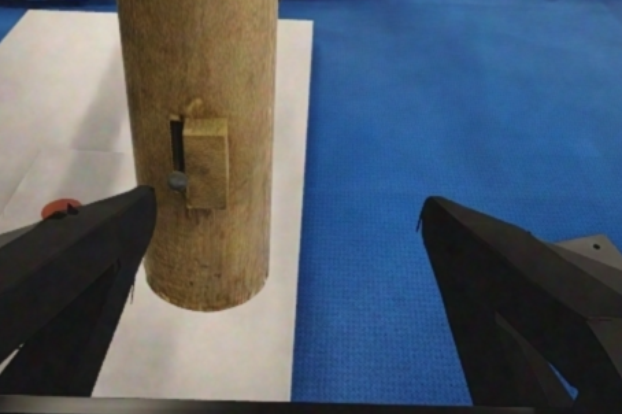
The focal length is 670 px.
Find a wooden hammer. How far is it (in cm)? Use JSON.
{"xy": [207, 124], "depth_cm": 17.6}
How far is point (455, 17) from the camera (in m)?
0.560
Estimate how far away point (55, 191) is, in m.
0.319
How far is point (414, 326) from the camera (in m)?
0.300
